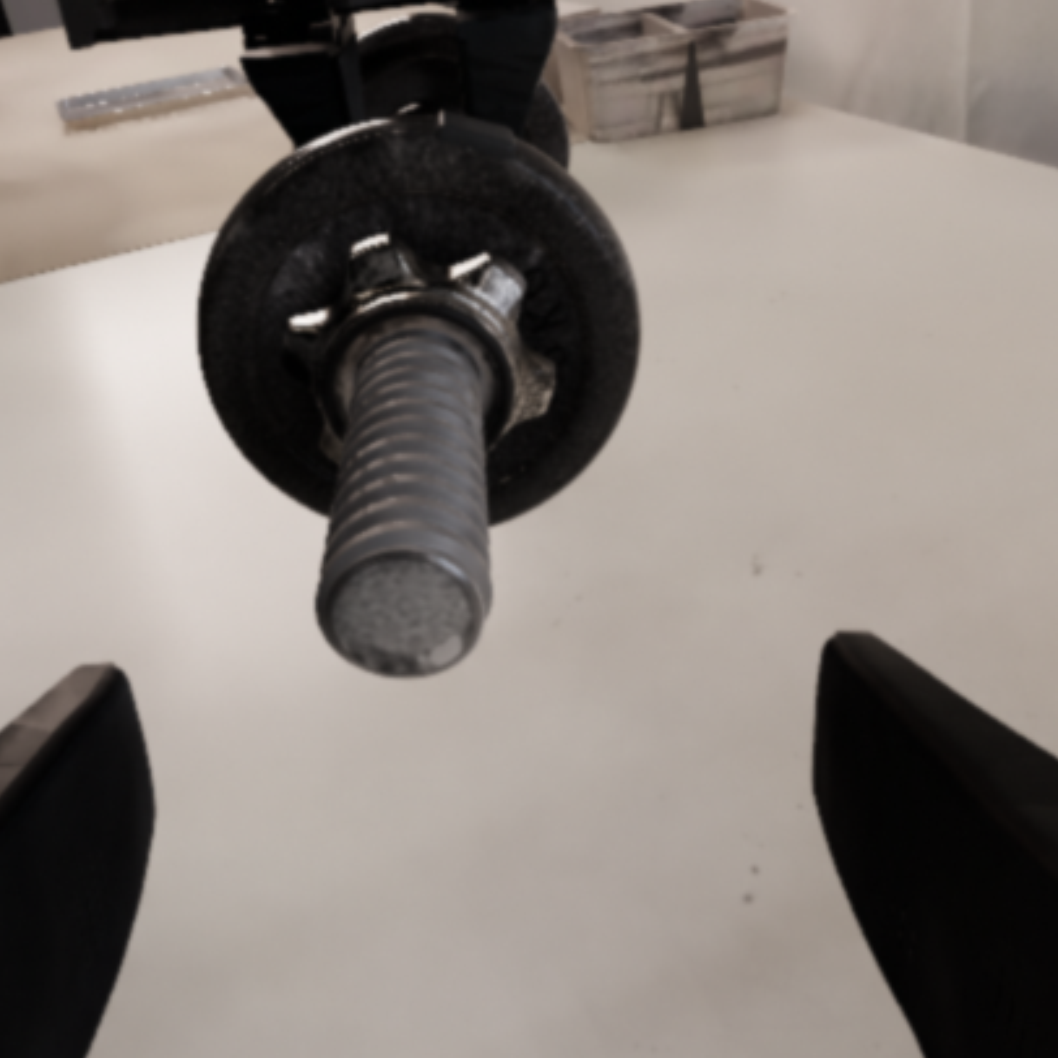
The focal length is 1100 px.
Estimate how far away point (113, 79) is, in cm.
155.1
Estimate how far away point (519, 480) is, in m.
0.242
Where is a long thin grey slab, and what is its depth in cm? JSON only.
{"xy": [212, 87], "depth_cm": 140.5}
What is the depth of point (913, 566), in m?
0.423
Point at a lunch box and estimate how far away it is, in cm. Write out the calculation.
Location: (715, 35)
Edges: (560, 85), (786, 49)
Size in pixels = sqrt((786 - 560)^2 + (85 - 49)^2) = 229 px
True size: about 20.3 cm
Distance from the camera = focal length * true size / size in pixels = 1100 * 20.3 / 229 = 97.5 cm
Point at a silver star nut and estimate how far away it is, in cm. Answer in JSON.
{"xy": [517, 384], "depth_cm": 21.3}
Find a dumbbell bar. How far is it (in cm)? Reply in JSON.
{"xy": [379, 608], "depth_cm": 14.8}
